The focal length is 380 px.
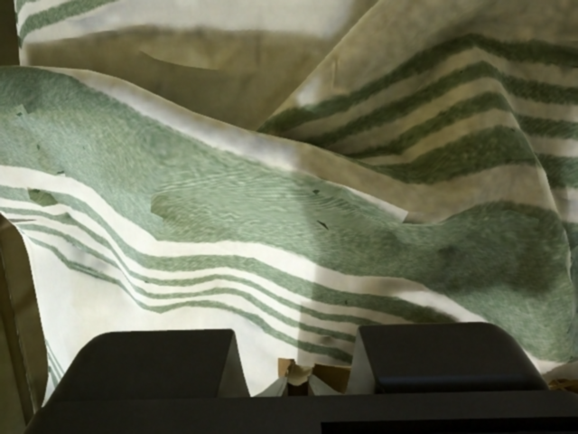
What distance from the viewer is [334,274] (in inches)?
6.31

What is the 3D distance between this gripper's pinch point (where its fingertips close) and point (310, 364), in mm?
45

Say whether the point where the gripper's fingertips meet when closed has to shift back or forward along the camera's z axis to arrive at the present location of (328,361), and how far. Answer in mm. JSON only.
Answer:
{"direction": "forward", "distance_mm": 41}

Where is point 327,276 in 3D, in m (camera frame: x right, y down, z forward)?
(0.016, 0.025, 0.162)

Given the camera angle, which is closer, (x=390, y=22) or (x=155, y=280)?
(x=390, y=22)

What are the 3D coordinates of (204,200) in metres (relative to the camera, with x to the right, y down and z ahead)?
(-0.030, -0.006, 0.137)

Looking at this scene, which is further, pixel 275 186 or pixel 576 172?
pixel 576 172

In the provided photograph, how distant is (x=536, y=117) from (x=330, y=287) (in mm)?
100

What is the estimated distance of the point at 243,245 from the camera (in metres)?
0.162

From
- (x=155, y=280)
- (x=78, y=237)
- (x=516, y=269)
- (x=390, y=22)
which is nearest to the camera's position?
(x=390, y=22)

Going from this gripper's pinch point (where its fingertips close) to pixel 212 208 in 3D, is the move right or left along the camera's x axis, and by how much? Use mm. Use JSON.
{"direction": "left", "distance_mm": 31}

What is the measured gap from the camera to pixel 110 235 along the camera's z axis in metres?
0.186

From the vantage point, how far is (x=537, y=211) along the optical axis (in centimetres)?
11.7

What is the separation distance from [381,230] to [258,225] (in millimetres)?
46

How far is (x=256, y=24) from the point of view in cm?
15.2

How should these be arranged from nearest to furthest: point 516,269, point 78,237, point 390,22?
point 390,22
point 516,269
point 78,237

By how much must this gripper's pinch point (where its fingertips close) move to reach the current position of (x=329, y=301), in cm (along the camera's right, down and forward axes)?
(1.5, -2.9, 1.9)

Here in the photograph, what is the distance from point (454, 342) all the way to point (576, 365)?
0.149 meters

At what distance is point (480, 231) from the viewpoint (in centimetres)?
12.9

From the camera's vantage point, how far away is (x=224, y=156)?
0.114 meters

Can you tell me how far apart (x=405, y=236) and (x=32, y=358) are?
801mm

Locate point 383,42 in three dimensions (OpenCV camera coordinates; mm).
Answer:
(27, -50, 110)

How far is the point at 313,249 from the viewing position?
15.1 cm

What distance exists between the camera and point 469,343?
4.7cm

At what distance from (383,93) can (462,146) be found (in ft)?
0.100

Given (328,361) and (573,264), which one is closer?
(573,264)

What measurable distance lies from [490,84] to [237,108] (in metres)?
0.095
